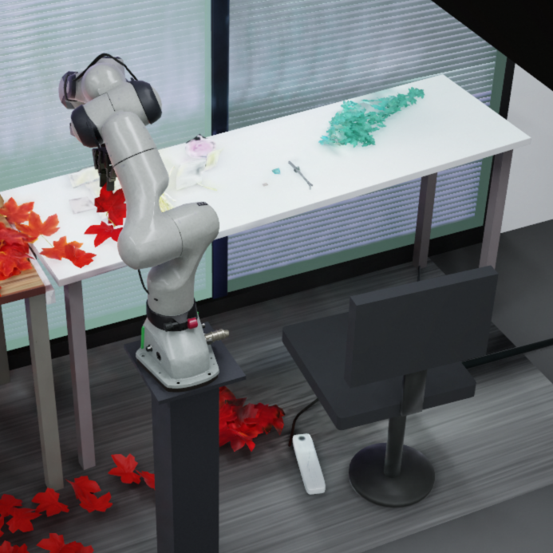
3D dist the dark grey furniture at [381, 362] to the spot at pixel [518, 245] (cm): 176
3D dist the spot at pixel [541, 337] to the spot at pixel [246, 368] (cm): 103
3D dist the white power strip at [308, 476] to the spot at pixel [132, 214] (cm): 128
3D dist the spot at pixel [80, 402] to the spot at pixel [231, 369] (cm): 79
